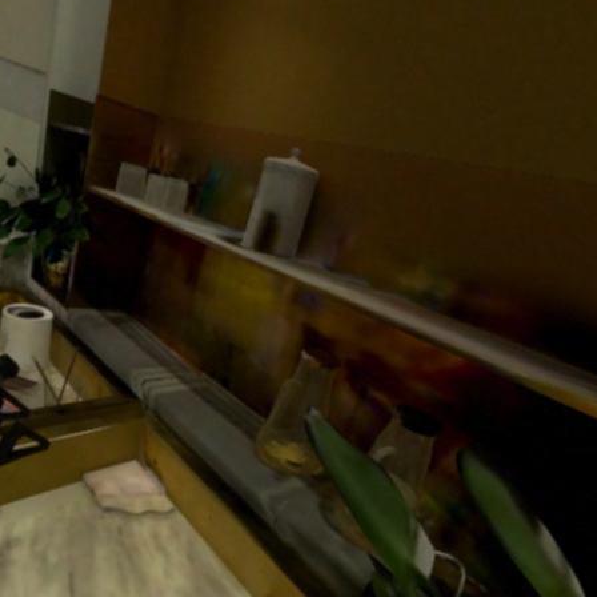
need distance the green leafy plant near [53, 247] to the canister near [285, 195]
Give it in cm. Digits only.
90

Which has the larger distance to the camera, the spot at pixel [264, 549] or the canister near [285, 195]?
canister near [285, 195]

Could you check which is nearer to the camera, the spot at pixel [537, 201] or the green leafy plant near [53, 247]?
spot at pixel [537, 201]

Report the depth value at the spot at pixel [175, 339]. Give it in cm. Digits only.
120

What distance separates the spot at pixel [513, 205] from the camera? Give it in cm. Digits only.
72

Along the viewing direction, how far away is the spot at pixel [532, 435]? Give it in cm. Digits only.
69

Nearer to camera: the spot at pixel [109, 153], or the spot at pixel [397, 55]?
spot at pixel [397, 55]

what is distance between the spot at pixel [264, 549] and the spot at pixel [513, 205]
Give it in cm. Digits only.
65

